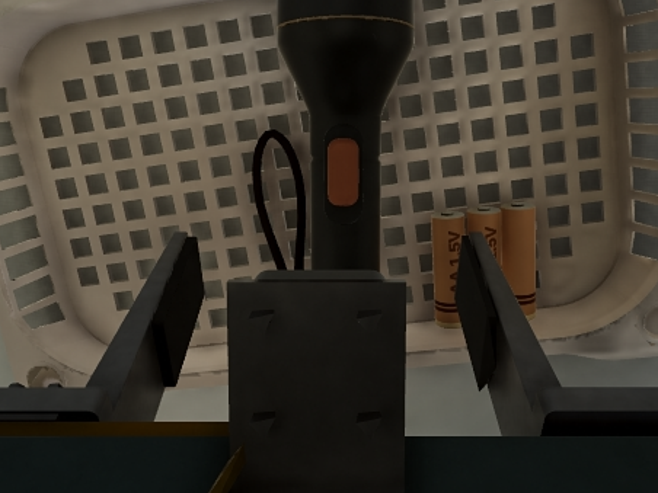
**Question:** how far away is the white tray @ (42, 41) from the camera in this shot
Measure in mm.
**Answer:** 255

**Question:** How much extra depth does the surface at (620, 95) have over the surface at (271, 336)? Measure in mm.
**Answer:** 148

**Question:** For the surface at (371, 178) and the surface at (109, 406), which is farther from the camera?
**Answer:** surface at (371, 178)

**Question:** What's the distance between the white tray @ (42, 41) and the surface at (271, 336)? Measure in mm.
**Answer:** 222

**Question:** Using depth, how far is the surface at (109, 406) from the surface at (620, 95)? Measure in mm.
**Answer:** 220

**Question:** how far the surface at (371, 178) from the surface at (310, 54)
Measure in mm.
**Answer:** 49

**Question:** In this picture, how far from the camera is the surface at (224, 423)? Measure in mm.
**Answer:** 117

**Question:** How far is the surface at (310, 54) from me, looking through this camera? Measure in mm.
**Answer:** 202

